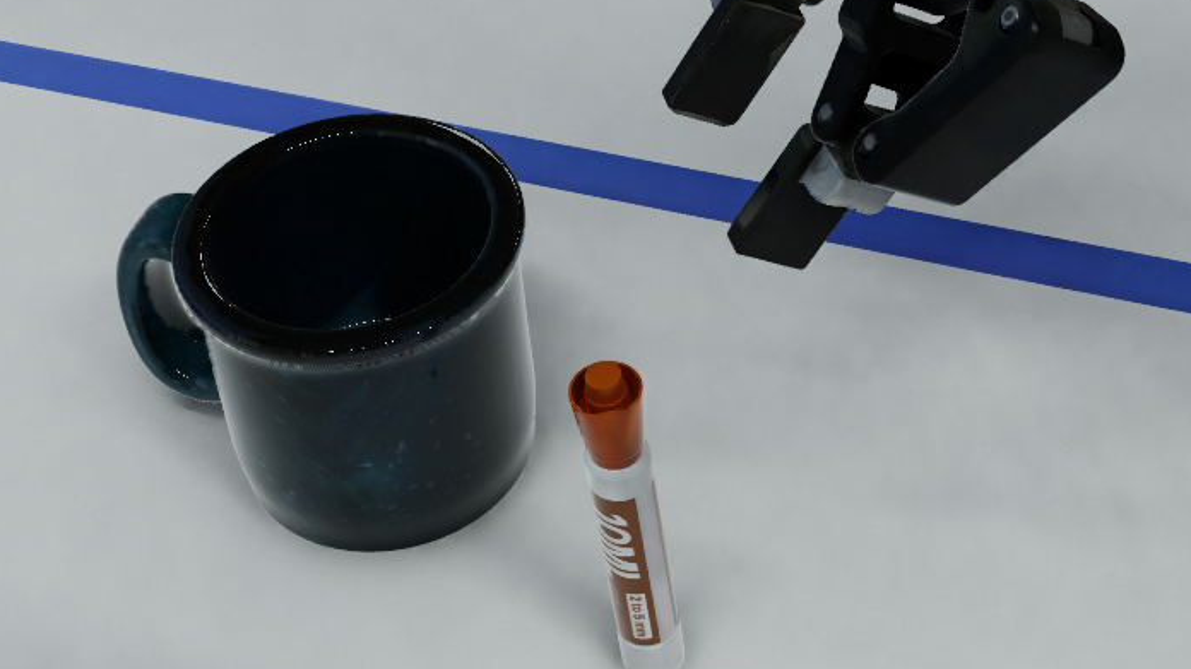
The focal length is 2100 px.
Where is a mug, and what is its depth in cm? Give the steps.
Pixel: (356, 233)
Edge pixels: (313, 121), (338, 549)
Apparent span = √((338 - 313)² + (549 - 121)²) = 429 px
True span ≈ 12.9 cm
Depth = focal length × true span / apparent span = 2100 × 12.9 / 429 = 63.1 cm
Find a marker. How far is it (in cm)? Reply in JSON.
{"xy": [622, 548], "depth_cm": 55.0}
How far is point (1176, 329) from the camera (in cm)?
67.9
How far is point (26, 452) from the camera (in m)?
0.680
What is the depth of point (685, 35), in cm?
82.5
